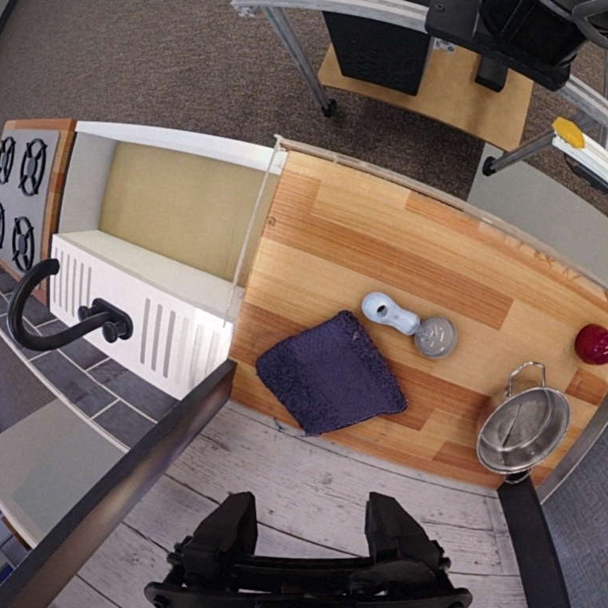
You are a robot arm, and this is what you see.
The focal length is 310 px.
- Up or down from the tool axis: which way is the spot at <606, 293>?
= up
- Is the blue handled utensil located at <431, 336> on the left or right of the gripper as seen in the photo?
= right
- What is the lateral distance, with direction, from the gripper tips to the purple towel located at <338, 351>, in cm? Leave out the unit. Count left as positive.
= -1.9
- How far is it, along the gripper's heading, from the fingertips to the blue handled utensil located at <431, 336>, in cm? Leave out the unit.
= 9.6
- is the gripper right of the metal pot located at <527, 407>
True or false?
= False.
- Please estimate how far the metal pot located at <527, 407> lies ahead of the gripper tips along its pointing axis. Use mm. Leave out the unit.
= 120
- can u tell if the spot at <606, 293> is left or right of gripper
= right
